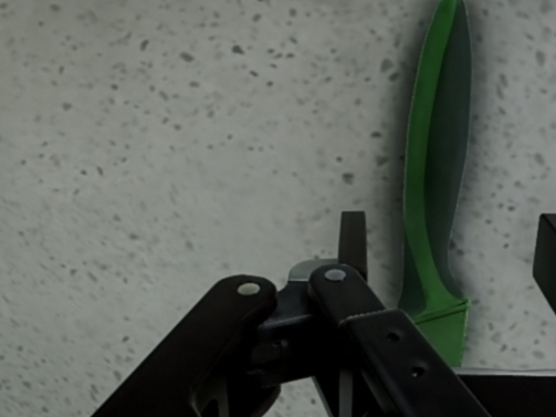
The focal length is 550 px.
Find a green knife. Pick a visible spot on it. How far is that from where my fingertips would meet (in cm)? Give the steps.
Where the fingertips would meet: pixel (447, 238), depth ~ 16.9 cm
Green knife: pixel (429, 163), depth ~ 18.6 cm
Forward = object depth - fingertip depth = 18.6 - 16.9 = 1.7 cm
Right of the fingertips ~ -0.3 cm
Down from the fingertips ~ -2.4 cm
Distance = sqrt(forward**2 + right**2 + down**2) = sqrt(1.7**2 + (-0.3)**2 + (-2.4)**2) = 3.0 cm
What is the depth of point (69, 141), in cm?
21.8
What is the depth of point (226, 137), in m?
0.210
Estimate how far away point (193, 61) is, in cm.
20.4
